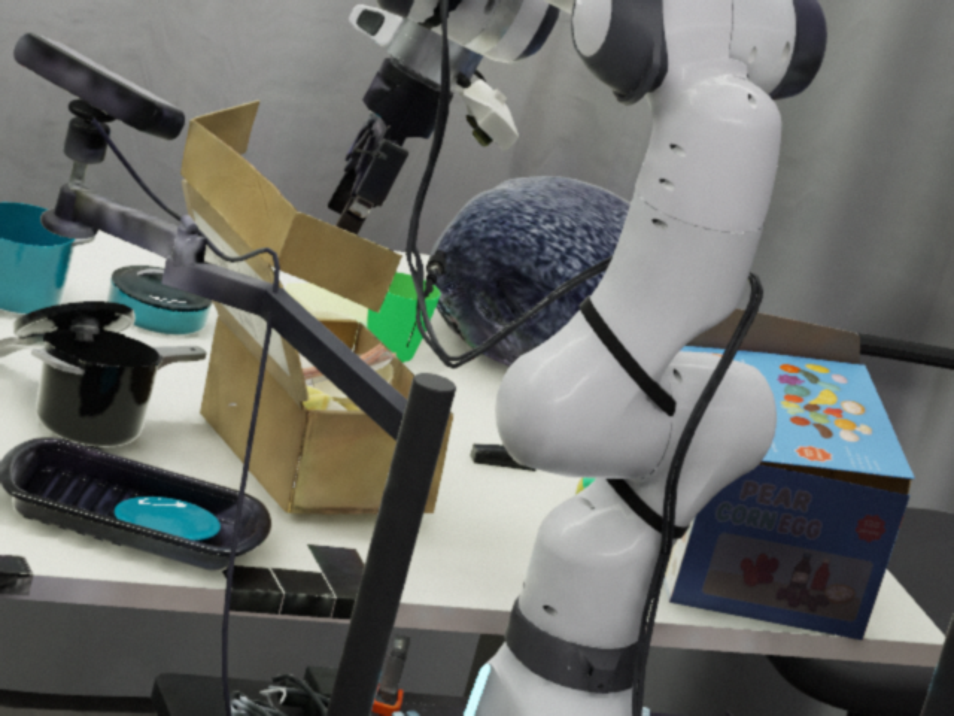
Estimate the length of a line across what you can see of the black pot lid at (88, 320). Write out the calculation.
Actual span ≈ 12.1 cm
Endpoints: (13, 334), (134, 312)
Span in the image = √((134 - 13)² + (334 - 312)²) = 123 px
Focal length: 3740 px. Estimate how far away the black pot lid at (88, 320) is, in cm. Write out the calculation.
Distance = focal length × actual span / span in the image = 3740 × 12.1 / 123 = 367.9 cm
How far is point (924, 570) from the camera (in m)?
4.667
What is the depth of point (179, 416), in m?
3.764
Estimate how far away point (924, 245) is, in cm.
493.6
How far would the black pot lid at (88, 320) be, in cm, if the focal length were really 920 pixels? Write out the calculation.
Distance = focal length × actual span / span in the image = 920 × 12.1 / 123 = 90.5 cm
